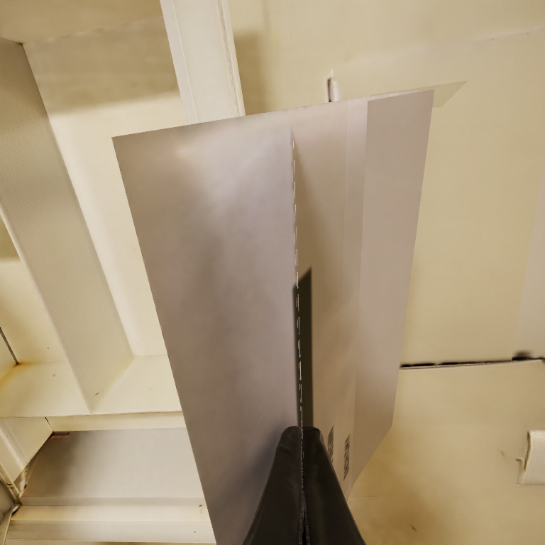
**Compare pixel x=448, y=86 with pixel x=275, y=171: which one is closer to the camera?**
pixel x=275, y=171

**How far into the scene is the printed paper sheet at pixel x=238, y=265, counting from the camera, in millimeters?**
62

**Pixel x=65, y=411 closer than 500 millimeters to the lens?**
Yes.

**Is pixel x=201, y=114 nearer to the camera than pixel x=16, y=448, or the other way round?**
pixel x=201, y=114

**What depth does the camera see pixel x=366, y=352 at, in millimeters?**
164

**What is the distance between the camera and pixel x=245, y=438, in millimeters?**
76

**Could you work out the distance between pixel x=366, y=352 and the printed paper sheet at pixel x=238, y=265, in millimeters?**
119

